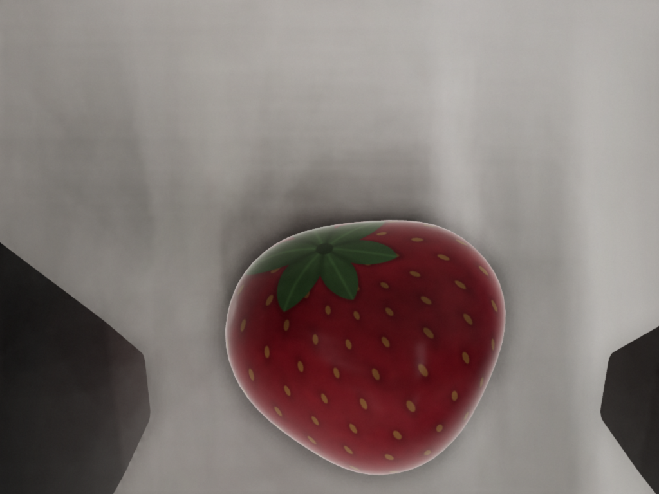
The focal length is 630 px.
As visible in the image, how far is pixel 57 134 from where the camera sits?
130mm

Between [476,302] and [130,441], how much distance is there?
57 millimetres

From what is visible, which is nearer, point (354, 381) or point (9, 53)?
point (354, 381)

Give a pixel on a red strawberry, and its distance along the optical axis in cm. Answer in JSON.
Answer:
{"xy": [370, 314], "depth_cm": 9.8}

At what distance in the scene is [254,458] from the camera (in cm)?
13.0

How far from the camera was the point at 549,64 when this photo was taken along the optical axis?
132 mm

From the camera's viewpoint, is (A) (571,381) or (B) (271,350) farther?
(A) (571,381)

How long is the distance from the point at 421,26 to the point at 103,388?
0.095 m

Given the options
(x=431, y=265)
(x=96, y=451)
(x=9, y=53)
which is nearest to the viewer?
(x=96, y=451)

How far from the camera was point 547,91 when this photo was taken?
0.132m

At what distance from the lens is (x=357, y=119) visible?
0.430 ft

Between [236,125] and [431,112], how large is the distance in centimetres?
4.1

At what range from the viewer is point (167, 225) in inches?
5.12

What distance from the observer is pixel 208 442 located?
0.130m

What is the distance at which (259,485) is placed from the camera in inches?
5.11

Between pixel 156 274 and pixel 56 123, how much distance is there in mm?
38

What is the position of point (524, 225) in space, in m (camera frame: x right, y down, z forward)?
(0.041, -0.005, 0.131)

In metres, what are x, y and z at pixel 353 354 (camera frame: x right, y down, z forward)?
(0.004, 0.017, 0.097)
